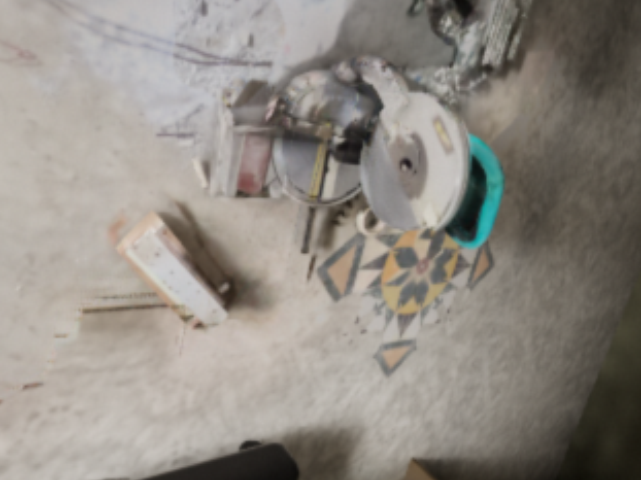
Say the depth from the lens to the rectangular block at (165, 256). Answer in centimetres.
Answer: 111.0 cm
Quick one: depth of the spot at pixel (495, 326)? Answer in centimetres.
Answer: 219.1 cm
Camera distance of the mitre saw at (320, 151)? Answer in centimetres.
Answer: 124.1 cm
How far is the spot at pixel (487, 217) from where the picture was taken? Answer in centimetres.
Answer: 95.3 cm
